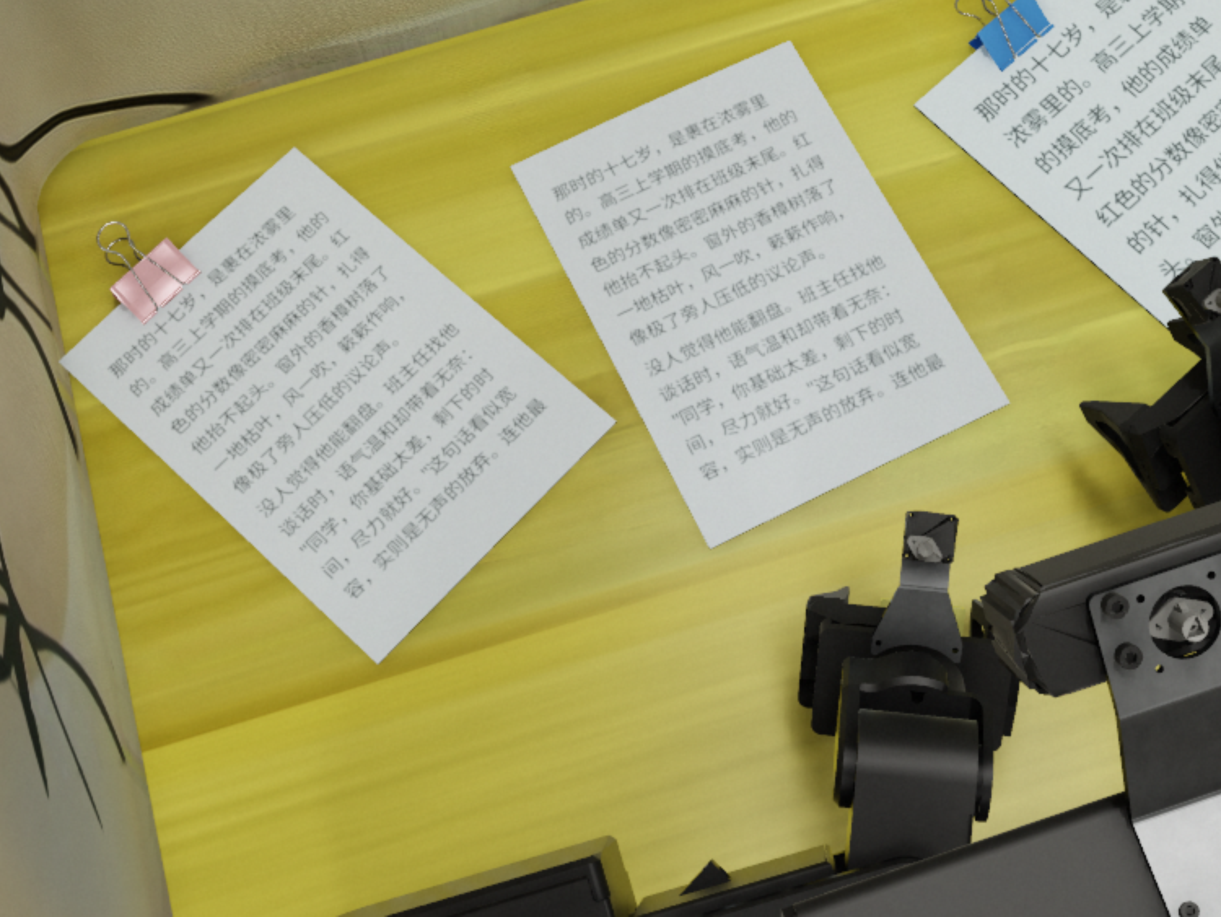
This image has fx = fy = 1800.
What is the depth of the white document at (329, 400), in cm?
113.2
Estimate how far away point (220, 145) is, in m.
1.200
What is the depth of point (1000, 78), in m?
1.187
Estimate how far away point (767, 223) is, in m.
1.159
